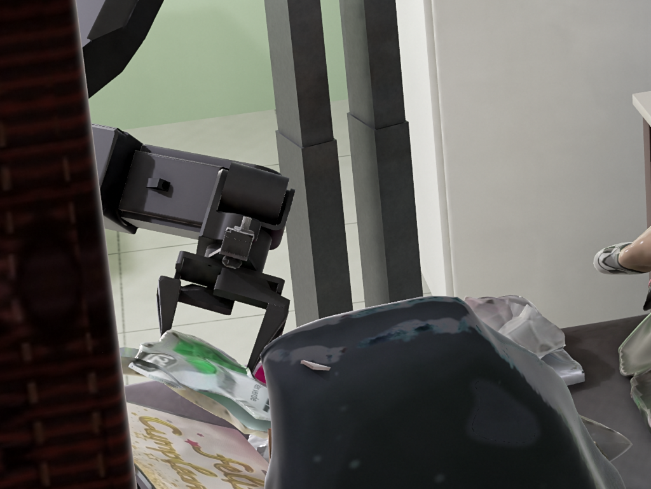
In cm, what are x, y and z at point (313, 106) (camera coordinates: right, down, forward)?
(-1.4, -15.9, 260.7)

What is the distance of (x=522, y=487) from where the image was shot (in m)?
1.613

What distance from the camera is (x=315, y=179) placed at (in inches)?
103.79

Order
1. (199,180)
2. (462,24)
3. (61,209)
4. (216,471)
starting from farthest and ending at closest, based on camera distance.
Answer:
(462,24) → (199,180) → (216,471) → (61,209)

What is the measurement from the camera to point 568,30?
154.89 inches

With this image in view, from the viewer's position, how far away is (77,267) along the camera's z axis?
1.429 meters

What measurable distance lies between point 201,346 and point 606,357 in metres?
0.420

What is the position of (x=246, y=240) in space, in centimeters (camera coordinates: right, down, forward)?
(-7.1, -0.3, 202.7)

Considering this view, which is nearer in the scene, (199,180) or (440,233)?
(199,180)

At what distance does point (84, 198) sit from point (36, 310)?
0.267ft

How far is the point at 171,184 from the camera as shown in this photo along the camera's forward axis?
2216 mm

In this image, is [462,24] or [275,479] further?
[462,24]

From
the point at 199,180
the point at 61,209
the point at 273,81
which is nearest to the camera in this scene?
the point at 61,209

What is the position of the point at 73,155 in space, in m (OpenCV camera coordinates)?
(-0.156, -0.055, 1.398)

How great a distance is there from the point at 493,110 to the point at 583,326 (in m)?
1.697

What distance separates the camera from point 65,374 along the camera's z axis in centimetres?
145.7

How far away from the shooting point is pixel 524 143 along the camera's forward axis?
13.133 feet

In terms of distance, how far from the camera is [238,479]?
2.003 m

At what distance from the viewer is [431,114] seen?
396.5cm

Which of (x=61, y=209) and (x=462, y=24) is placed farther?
(x=462, y=24)

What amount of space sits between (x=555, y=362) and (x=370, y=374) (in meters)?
0.653

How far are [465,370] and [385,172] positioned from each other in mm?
1120

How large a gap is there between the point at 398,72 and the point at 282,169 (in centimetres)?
18.2
